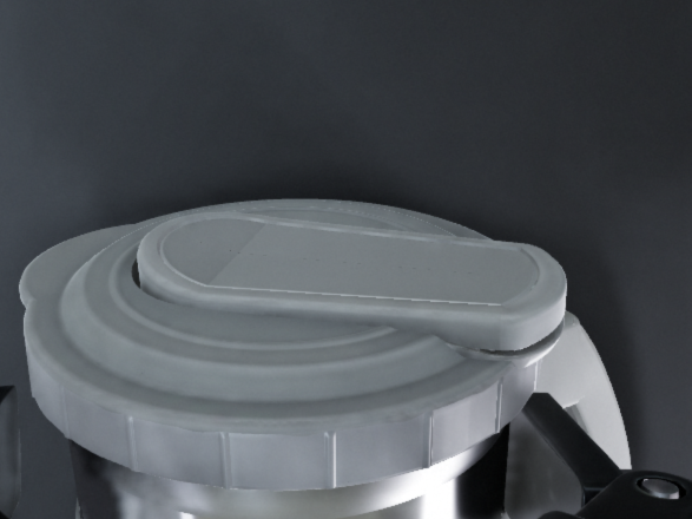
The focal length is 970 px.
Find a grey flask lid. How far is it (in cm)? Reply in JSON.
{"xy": [230, 362], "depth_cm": 13.6}
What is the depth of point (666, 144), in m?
0.201
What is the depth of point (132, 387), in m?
0.137
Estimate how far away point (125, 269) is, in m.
0.167
